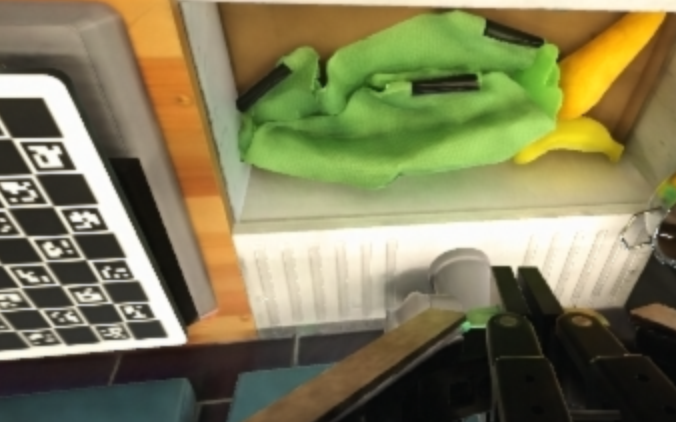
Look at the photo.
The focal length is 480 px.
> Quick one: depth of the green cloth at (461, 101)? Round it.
about 34 cm
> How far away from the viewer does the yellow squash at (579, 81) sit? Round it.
about 31 cm
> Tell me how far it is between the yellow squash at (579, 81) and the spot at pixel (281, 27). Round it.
about 21 cm
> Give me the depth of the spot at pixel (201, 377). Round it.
about 39 cm
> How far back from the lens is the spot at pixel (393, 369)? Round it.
about 10 cm
